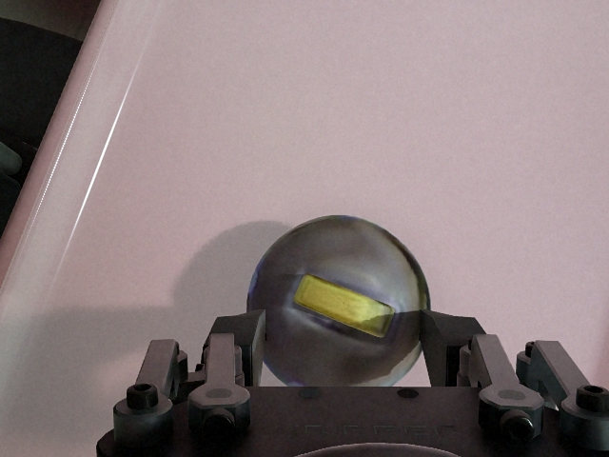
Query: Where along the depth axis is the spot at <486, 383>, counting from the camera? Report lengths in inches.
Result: 5.2 inches
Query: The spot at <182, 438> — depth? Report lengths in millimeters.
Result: 118 millimeters
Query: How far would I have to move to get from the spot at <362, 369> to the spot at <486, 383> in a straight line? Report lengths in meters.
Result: 0.088 meters
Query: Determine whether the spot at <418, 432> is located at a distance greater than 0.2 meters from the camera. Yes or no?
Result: No
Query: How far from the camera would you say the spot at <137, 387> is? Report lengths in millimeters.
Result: 117 millimeters
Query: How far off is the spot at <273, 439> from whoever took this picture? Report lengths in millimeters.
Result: 117 millimeters
